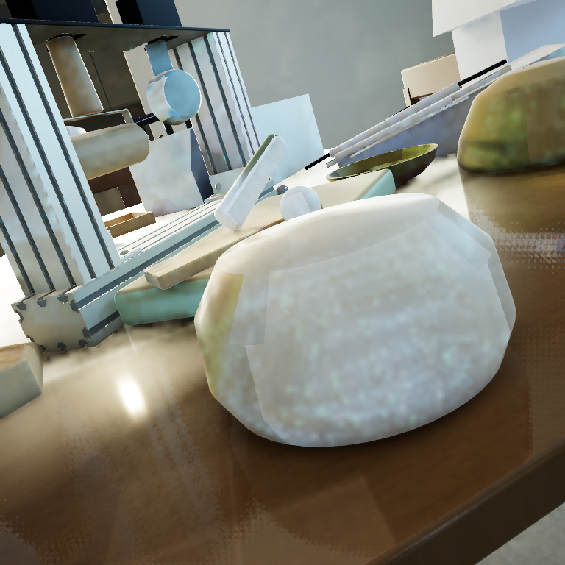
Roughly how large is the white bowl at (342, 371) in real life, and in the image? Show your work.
Physical size ≈ 13.9 cm
Edge pixels: (203, 361), (508, 284)
Size in pixels = √((508 − 203)² + (361 − 284)²) = 315 px
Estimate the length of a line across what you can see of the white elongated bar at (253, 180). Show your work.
Physical size ≈ 10.4 cm
Edge pixels: (223, 225), (283, 139)
Size in pixels = √((283 − 223)² + (225 − 139)²) = 105 px
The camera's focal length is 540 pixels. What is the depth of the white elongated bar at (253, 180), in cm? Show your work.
Distance from the camera = focal length × physical size / size in pixels = 540 × 10.4 / 105 = 53.5 cm
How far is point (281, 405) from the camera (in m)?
0.22
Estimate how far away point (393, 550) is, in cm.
17.0
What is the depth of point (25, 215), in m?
0.46
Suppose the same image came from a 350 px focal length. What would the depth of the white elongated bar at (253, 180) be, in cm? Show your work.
Distance from the camera = focal length × physical size / size in pixels = 350 × 10.4 / 105 = 34.7 cm
